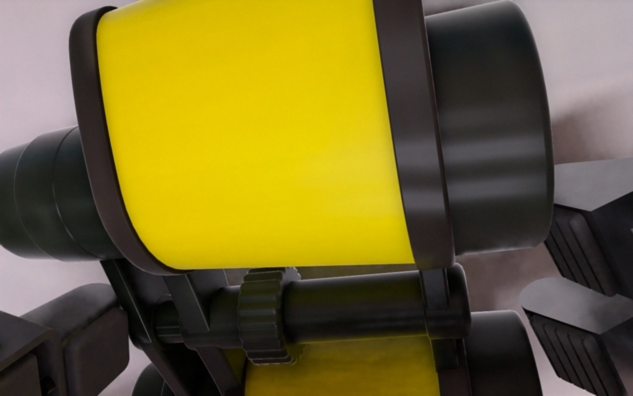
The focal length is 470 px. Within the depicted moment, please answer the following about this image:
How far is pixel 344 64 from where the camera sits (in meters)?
0.07

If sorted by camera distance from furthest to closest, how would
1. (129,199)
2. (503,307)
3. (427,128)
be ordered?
(503,307), (129,199), (427,128)

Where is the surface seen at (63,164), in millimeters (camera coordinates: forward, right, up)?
(101, -55, 7)

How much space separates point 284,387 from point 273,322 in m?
0.03

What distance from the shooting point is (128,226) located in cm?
9.3

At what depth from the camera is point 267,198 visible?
0.08 m

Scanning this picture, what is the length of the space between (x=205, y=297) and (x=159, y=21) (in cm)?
6.7

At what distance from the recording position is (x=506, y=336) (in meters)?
0.12

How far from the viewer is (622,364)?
103 mm

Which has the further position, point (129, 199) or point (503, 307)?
point (503, 307)

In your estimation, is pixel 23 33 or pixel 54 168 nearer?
pixel 54 168

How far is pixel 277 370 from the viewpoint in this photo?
0.435 feet

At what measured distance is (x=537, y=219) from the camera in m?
0.08

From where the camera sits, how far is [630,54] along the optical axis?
0.12 metres

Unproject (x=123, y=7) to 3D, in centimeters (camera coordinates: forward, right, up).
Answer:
(9.3, -3.8, 3.8)

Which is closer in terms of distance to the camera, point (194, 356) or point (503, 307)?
point (194, 356)

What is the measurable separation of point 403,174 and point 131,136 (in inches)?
2.05

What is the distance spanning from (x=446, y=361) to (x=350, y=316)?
1.05 inches

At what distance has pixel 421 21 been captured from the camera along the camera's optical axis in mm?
70

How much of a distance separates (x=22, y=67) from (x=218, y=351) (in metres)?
0.10

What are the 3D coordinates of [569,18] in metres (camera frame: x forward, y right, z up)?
(0.121, 0.066, 0.047)

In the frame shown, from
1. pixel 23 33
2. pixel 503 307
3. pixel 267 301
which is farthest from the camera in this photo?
pixel 503 307

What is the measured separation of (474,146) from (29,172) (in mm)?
93
